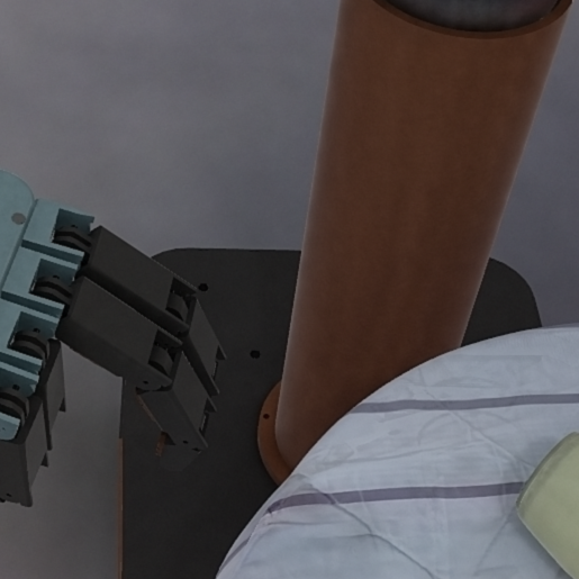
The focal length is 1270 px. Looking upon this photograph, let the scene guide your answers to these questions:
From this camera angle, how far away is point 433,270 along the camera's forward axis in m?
0.989

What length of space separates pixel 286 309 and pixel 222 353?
849 mm

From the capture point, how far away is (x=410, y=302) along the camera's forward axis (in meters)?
1.016

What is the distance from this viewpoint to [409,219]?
0.944 m

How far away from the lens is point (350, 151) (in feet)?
3.048

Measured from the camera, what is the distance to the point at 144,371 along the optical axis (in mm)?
494

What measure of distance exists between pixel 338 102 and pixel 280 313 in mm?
515

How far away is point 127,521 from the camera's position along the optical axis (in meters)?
1.219

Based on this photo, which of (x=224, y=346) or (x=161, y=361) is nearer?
(x=161, y=361)

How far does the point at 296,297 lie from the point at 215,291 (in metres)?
0.307

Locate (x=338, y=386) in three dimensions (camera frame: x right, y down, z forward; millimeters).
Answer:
(44, 85, 1117)

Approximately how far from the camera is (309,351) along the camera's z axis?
1118 millimetres

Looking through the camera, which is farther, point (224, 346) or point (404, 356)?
point (224, 346)

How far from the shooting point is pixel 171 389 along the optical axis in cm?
50.4

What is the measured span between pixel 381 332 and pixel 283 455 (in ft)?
0.877

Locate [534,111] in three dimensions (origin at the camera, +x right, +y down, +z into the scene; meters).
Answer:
(0.176, -0.127, 0.915)
